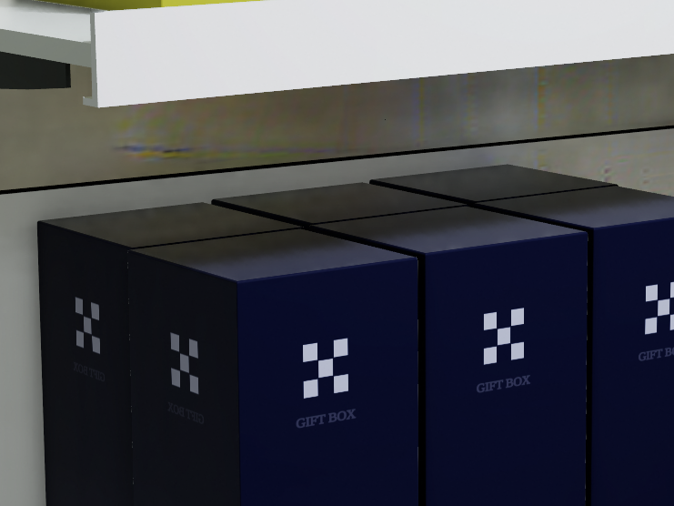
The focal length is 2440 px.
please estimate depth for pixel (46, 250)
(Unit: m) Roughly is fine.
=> 1.6 m
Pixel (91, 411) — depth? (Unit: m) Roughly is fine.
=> 1.6 m
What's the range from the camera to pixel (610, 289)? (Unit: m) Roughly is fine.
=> 1.6 m
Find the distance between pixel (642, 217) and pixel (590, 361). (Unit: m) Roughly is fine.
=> 0.1 m
